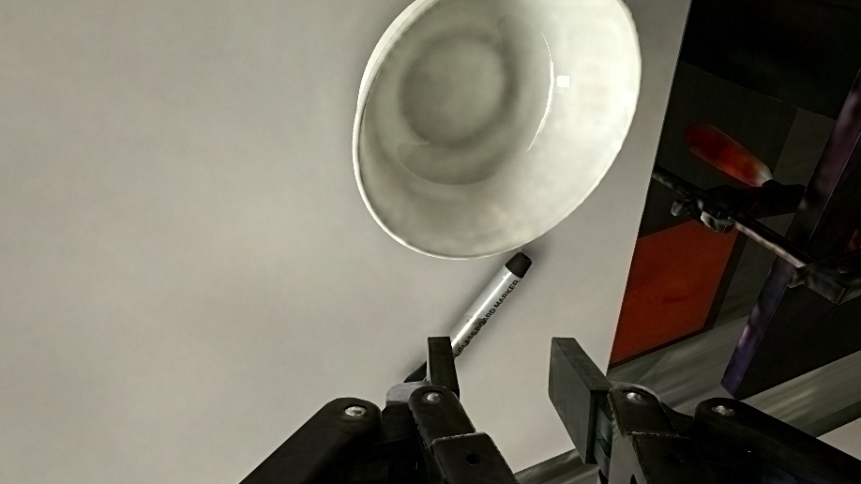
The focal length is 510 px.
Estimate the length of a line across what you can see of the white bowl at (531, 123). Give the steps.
Actual size ≈ 12.6 cm
Opposite edges: (355, 178), (638, 36)
Size in the image = √((638 − 355)² + (178 − 36)²) = 317 px
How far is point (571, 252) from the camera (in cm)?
36.2
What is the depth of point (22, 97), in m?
0.199
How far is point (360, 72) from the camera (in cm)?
23.7
